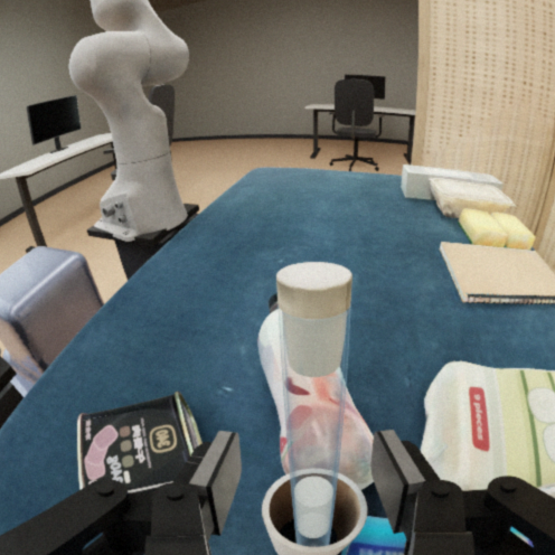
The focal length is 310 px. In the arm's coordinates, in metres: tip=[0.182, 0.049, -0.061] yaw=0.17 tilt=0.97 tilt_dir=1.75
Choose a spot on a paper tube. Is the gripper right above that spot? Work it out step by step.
Paper tube: pixel (355, 513)
Going straight down, the gripper lands at: (306, 485)
Gap right in the image ≈ 0.025 m
Gap up in the image ≈ -0.012 m
Image right, in the arm's axes = (cos(yaw), sin(yaw)) = (cos(0.17), sin(0.17)) = (0.986, 0.169)
Image up, in the arm's axes = (-sin(yaw), cos(yaw)) = (-0.169, 0.986)
Move = gap right × image right + gap up × image up = 0.025 × (0.986, 0.169) + (-0.012) × (-0.169, 0.986) = (0.027, -0.008) m
New position = tip + move = (0.182, 0.049) + (0.027, -0.008) = (0.209, 0.041) m
Length of the move = √(0.027² + (-0.008)²) = 0.028 m
Lined up (within 0.02 m)? 0.028 ≥ 0.02, so no
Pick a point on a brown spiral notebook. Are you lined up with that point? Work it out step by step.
Brown spiral notebook: pixel (481, 285)
Going straight down, the gripper lands at: (306, 485)
Gap right in the image ≈ 0.255 m
Gap up in the image ≈ 0.266 m
Image right, in the arm's axes = (cos(yaw), sin(yaw)) = (cos(0.17), sin(0.17)) = (0.986, 0.169)
Image up, in the arm's axes = (-sin(yaw), cos(yaw)) = (-0.169, 0.986)
Move = gap right × image right + gap up × image up = 0.255 × (0.986, 0.169) + 0.266 × (-0.169, 0.986) = (0.206, 0.305) m
New position = tip + move = (0.182, 0.049) + (0.206, 0.305) = (0.388, 0.354) m
Length of the move = √(0.206² + 0.305²) = 0.368 m
Lined up (within 0.02 m)? 0.368 ≥ 0.02, so no
